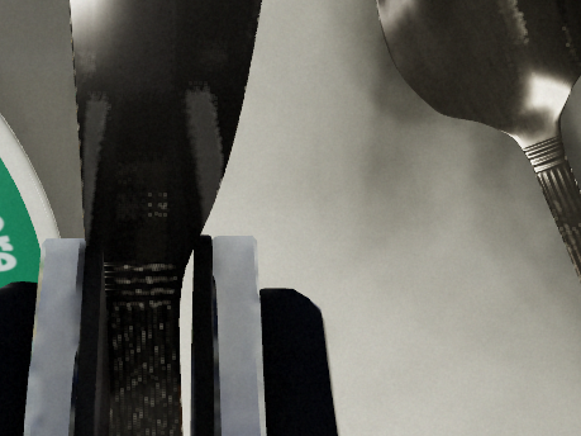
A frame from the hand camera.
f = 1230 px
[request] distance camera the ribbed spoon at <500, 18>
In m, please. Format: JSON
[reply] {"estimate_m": 0.245}
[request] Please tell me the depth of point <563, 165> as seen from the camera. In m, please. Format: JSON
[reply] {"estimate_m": 0.259}
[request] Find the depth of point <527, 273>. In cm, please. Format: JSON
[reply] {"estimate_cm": 29.0}
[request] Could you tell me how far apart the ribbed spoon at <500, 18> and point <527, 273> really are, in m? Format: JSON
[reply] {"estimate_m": 0.069}
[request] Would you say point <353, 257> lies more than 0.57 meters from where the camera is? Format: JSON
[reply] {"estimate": false}
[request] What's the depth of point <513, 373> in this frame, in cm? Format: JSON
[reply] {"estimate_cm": 31.1}
